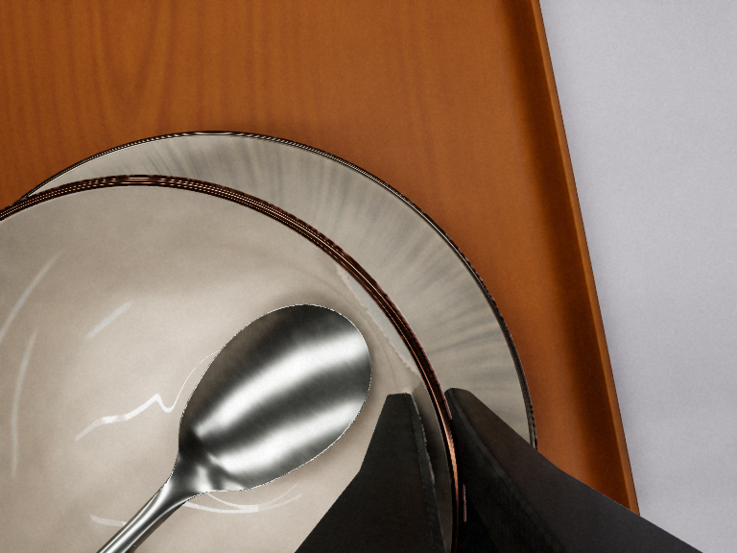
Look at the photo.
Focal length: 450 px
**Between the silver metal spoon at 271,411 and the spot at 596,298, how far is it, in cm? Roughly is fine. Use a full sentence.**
The silver metal spoon at 271,411 lies at a distance from the spot at 596,298 of about 10 cm.

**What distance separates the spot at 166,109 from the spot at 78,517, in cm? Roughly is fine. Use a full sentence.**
A string stretched from the spot at 166,109 to the spot at 78,517 would measure 13 cm.

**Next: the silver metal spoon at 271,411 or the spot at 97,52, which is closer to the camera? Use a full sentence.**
Of the silver metal spoon at 271,411 and the spot at 97,52, the lower depth value goes to the silver metal spoon at 271,411.

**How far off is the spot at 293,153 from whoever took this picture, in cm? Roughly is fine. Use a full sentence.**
Relative to the camera, the spot at 293,153 sits at a depth of 13 cm.

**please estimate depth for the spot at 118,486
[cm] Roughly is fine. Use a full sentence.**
The estimated depth of the spot at 118,486 from the camera is 13 cm.

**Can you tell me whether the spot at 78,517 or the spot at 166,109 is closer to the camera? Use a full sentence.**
Between the spot at 166,109 and the spot at 78,517, the nearer to the camera turns out to be the spot at 78,517.

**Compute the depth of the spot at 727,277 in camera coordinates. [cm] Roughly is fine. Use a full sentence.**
The distance from the camera to the spot at 727,277 is 14 cm.

